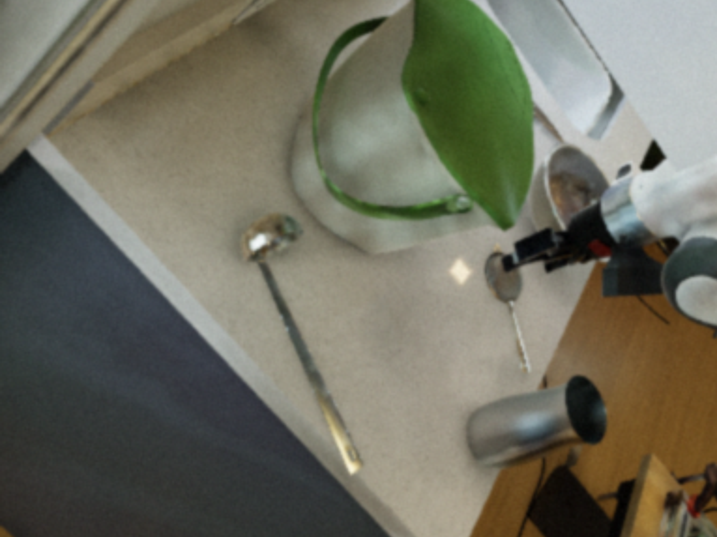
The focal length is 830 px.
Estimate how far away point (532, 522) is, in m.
2.416
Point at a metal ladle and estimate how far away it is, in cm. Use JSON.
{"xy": [259, 240], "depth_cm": 84.4}
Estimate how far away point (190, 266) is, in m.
0.833
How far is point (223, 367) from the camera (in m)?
0.910
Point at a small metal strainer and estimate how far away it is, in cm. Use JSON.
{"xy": [498, 277], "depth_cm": 116.7}
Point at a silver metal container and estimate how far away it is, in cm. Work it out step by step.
Position in the image: (551, 431)
Edges: (468, 442), (604, 404)
Size in pixels = sqrt((604 - 468)^2 + (442 - 404)^2) = 141 px
Actual size ≈ 17.2 cm
Depth = focal length * actual size / size in pixels = 830 * 17.2 / 141 = 101.2 cm
